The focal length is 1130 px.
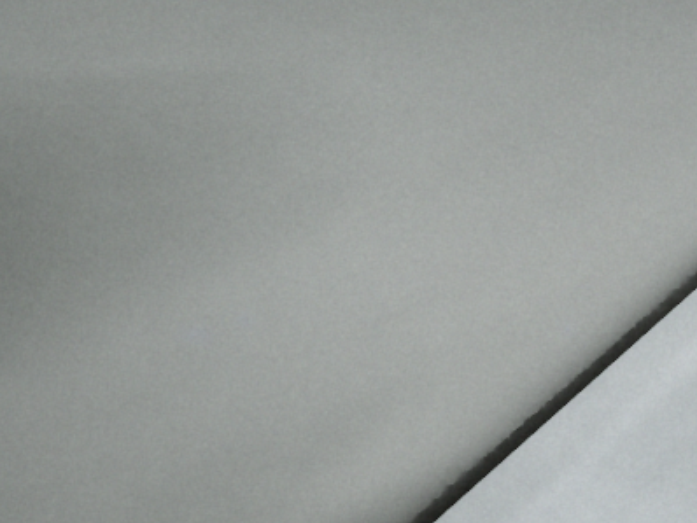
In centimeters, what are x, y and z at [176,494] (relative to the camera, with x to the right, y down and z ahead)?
(-3.0, 4.0, 19.7)

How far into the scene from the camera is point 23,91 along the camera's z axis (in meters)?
0.175

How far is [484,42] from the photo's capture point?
0.783 feet

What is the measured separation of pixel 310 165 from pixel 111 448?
0.063m

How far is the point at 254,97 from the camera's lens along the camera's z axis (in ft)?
0.664

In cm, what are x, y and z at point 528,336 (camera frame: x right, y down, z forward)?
(4.0, 1.7, 25.2)

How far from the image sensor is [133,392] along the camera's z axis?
191 mm

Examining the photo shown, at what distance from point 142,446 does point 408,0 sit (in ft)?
0.331

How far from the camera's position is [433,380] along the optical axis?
234mm

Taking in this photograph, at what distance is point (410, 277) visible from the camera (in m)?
0.229

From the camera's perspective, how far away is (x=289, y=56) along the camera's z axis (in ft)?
0.679

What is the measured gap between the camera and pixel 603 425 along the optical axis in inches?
9.33

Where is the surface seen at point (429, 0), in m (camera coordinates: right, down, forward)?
(0.017, -0.053, 0.228)

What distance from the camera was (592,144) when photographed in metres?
0.263
